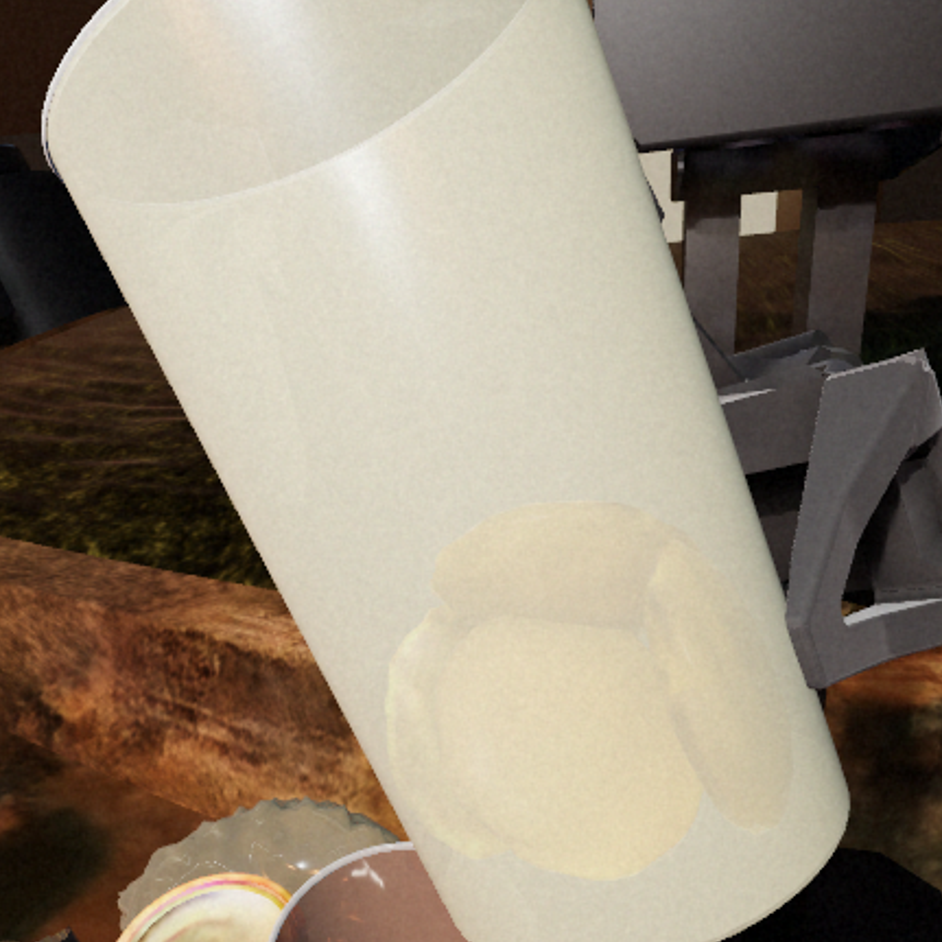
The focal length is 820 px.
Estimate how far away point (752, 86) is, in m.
0.502
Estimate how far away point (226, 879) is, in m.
0.323
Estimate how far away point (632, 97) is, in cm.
52.2
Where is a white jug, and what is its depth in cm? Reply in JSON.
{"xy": [589, 617], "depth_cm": 12.7}
